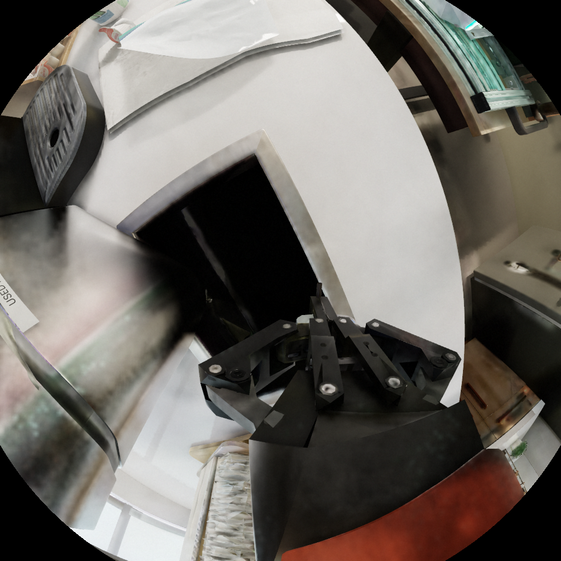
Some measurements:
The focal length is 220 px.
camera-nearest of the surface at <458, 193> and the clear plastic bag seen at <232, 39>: the clear plastic bag seen at <232, 39>
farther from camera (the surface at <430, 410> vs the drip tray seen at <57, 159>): the drip tray seen at <57, 159>
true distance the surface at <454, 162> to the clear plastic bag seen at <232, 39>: 55 inches
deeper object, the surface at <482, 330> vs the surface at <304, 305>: the surface at <482, 330>
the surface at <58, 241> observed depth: 5 inches
